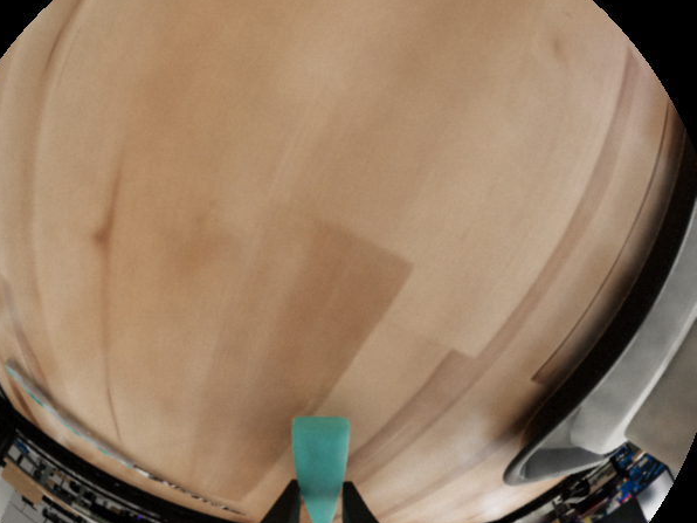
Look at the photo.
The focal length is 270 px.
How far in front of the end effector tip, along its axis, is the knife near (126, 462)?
2.4 centimetres
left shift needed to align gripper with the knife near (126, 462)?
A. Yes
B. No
A
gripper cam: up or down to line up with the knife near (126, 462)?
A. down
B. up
A
